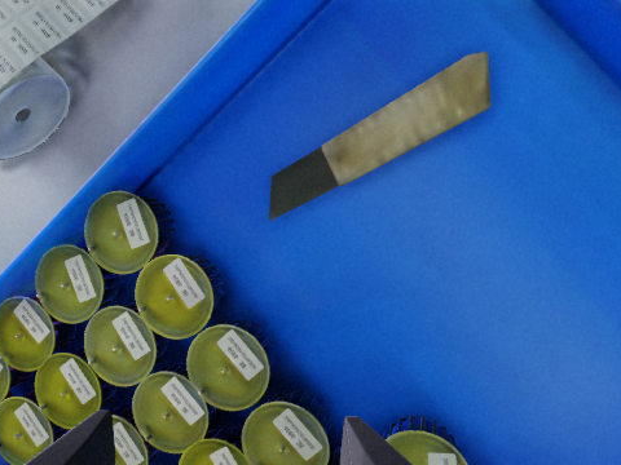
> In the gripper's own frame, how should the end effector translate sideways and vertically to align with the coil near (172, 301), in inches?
left: 1.1 in, then down: 1.1 in
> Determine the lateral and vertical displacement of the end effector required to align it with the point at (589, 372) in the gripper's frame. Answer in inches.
right: 5.2 in, then down: 1.6 in
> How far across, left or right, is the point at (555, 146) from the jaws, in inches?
right: 4.6 in
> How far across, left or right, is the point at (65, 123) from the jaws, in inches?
left: 3.4 in
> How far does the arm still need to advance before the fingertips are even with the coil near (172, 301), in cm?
around 11.1 cm
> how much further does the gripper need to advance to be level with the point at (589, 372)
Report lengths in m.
around 0.082 m
